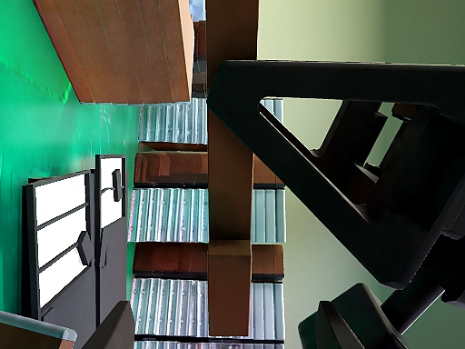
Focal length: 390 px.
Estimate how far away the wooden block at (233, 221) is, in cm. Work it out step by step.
Real size ≈ 1.5 cm
Endpoints: (208, 221), (251, 221)
Size in the image = 251 − 208 = 43 px
Distance = focal length × real size / size in the image = 390 × 1.5 / 43 = 13.6 cm
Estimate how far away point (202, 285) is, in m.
0.59
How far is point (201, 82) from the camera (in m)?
0.54
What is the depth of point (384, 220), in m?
0.11
